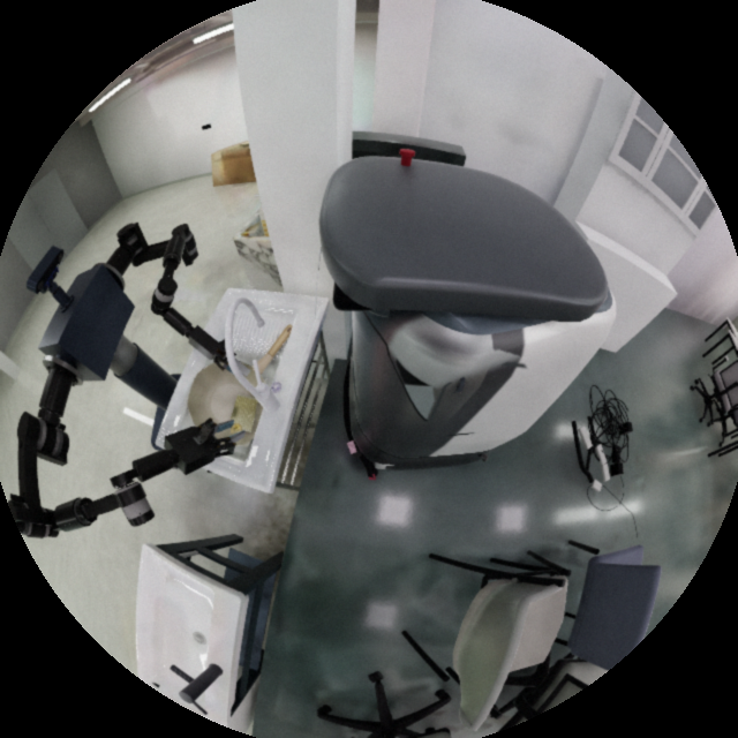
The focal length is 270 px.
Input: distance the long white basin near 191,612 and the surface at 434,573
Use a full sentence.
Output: The distance from the long white basin near 191,612 to the surface at 434,573 is 1020 mm.
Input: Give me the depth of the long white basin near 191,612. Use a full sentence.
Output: The depth of the long white basin near 191,612 is 507 mm.
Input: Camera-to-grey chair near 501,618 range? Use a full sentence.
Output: The grey chair near 501,618 has a depth from the camera of 396 mm.
